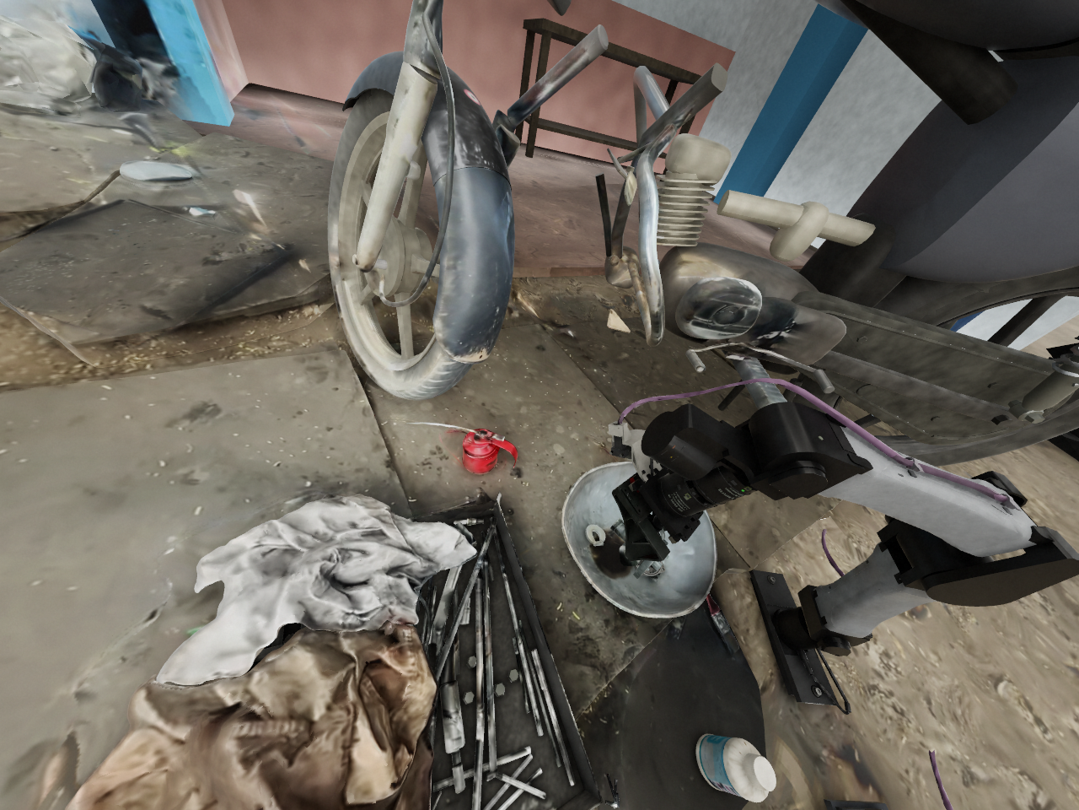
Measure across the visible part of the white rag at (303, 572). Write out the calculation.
True size ~ 17.7 cm
Opposite edges: (286, 513), (321, 630)
Size in pixels = sqrt((321 - 286)**2 + (630 - 513)**2) = 122 px
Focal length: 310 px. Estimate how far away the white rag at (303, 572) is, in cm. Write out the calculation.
Depth = focal length * true size / size in pixels = 310 * 17.7 / 122 = 45.0 cm
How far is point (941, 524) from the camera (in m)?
0.302
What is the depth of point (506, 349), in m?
0.964
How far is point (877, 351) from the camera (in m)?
0.580
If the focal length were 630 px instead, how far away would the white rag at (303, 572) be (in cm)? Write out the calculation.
Depth = focal length * true size / size in pixels = 630 * 17.7 / 122 = 91.4 cm
